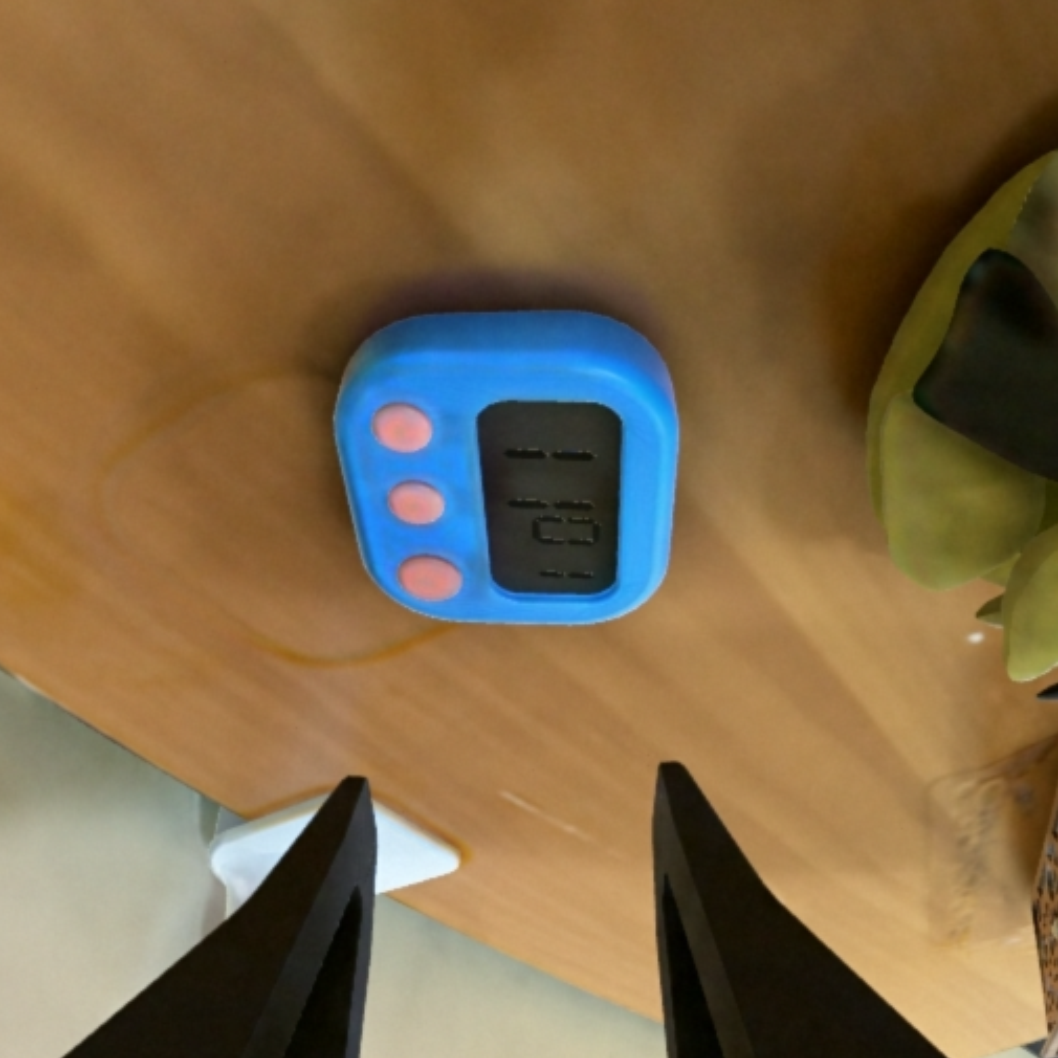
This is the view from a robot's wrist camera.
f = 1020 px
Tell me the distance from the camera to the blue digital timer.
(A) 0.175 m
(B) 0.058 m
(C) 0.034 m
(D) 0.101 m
A
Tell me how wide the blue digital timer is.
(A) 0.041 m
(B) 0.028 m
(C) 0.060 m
C
